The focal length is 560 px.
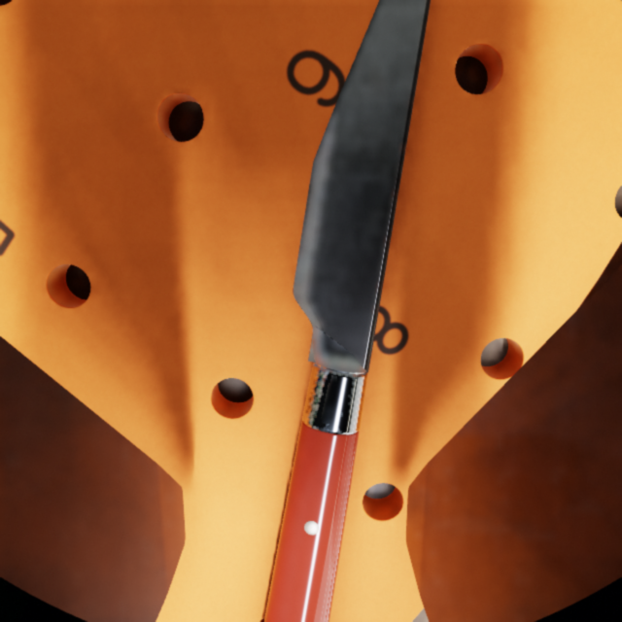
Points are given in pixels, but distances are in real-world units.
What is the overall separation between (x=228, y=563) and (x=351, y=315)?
0.06m

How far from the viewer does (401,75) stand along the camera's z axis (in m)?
0.10

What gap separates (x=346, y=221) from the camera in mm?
106

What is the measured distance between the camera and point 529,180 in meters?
0.11

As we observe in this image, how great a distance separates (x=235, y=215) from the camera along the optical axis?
0.354 ft

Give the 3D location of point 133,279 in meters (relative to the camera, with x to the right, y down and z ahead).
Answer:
(-0.035, -0.006, 0.110)

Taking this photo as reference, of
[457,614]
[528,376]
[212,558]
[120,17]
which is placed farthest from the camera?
[212,558]

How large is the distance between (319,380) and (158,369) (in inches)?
1.31

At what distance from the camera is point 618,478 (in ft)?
0.12

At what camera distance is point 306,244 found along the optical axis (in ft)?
0.35

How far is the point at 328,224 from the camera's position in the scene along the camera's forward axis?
0.11 m

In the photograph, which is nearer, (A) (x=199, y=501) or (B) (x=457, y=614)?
(B) (x=457, y=614)

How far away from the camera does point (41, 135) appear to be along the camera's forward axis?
4.11 inches

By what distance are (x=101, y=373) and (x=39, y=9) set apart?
69mm

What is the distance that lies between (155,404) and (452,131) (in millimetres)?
80

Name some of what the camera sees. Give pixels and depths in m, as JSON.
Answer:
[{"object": "knife", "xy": [377, 120], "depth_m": 0.103}]

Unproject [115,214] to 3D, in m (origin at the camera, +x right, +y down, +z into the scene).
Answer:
(-0.038, -0.019, 0.107)

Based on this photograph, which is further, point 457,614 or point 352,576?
point 352,576
